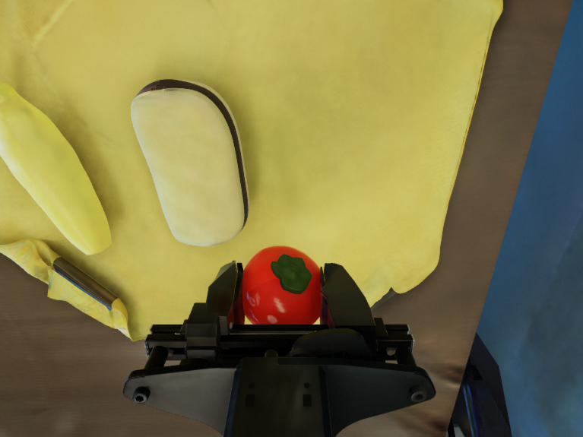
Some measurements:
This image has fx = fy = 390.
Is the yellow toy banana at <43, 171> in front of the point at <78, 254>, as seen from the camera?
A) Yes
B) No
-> A
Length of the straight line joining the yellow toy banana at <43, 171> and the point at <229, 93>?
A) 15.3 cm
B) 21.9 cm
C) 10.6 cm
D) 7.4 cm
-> C
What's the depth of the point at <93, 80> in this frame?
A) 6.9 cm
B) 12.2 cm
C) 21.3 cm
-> C
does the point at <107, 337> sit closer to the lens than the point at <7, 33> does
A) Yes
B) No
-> B
